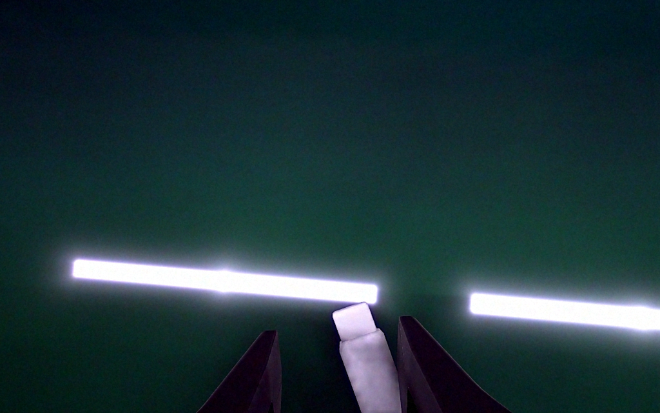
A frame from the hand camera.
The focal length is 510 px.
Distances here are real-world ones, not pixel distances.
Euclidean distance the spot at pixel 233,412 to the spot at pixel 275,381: 2.9 cm.
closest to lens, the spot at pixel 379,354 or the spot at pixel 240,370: The spot at pixel 240,370.
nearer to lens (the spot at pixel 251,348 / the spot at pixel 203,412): The spot at pixel 203,412.
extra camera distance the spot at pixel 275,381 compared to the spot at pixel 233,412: 2.8 cm.
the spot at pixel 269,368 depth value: 9.4 cm.
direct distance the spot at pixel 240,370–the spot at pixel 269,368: 0.7 cm.
